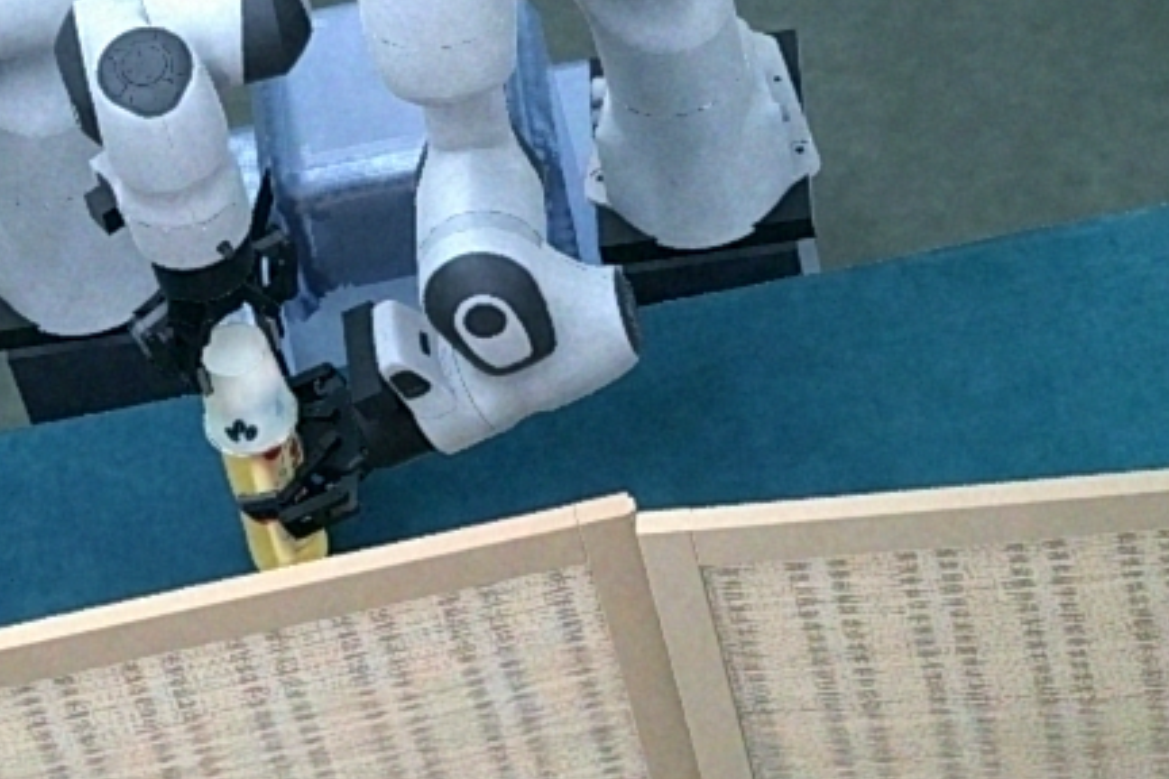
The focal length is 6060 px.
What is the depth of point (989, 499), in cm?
333.5
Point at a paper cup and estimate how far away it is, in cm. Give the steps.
Location: (250, 377)
Edge pixels: (250, 321), (250, 456)
Size in pixels = 456 - 321 = 135 px
True size ≈ 10.4 cm
Depth = focal length · true size / size in pixels = 6060 · 10.4 / 135 = 466.8 cm
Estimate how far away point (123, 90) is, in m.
4.220
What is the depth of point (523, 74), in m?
4.999
